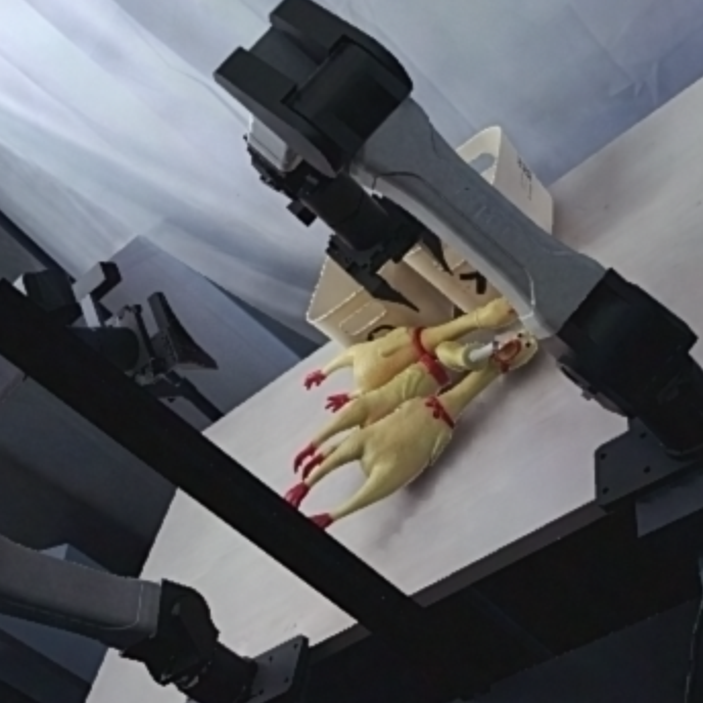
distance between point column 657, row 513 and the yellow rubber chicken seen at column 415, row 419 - 17.0 inches.
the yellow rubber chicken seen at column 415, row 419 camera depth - 43.1 inches.
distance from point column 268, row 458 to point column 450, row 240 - 35.1 inches.
